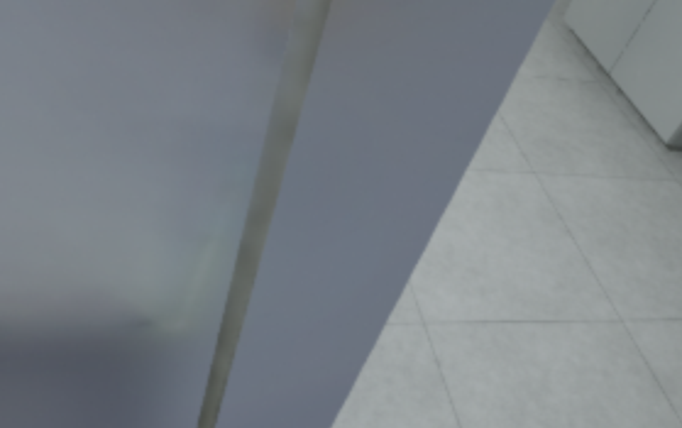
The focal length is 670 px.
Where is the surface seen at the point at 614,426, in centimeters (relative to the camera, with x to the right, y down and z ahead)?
(64.8, 50.8, 165.2)

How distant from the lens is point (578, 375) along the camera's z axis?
5.690ft

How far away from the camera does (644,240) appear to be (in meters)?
2.205

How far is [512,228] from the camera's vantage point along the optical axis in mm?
2076

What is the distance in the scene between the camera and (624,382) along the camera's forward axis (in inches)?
69.24

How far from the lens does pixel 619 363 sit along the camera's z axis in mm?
1802

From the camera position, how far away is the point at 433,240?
194.5 centimetres

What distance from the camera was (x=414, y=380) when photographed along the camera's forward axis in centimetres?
158.8

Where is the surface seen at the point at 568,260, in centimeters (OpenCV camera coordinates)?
(66.8, 13.7, 204.0)

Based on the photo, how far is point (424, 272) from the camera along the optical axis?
1.845 m

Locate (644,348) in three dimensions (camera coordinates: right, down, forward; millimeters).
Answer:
(809, 361, 1864)

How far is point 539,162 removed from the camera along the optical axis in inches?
93.18
